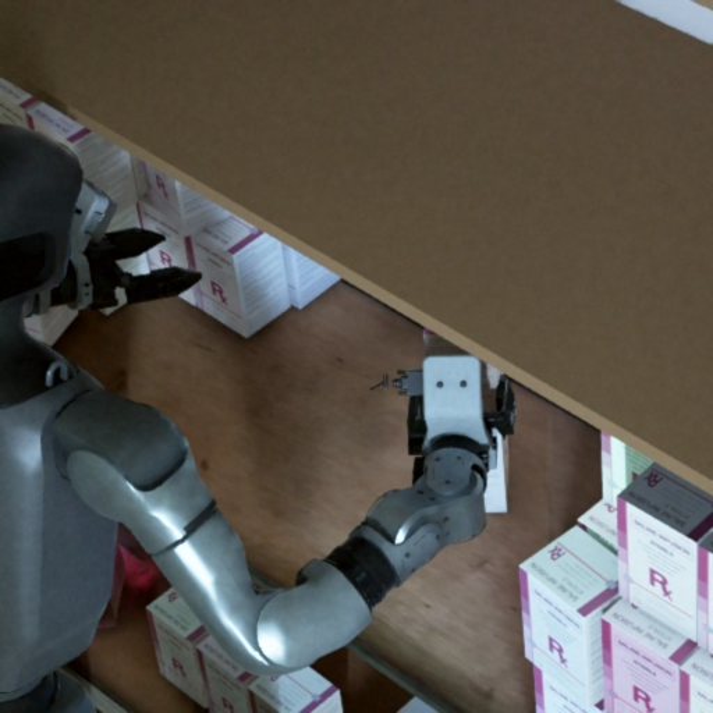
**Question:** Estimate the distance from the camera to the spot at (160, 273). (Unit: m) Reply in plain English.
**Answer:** The spot at (160, 273) appears at a camera distance of 2.28 metres.

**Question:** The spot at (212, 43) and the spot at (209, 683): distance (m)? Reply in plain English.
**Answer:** The distance from the spot at (212, 43) to the spot at (209, 683) is 0.86 metres.

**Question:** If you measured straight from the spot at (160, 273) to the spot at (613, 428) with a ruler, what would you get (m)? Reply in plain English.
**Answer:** The spot at (613, 428) lies at a distance from the spot at (160, 273) of about 0.72 metres.

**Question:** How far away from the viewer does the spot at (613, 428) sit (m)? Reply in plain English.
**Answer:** The z-distance from the camera to the spot at (613, 428) is 1.67 metres.

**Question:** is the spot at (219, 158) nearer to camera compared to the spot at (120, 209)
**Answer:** yes

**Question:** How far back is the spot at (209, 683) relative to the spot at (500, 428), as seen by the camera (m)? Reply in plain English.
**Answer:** From the camera, the spot at (209, 683) is more distant than the spot at (500, 428) by 0.49 metres.

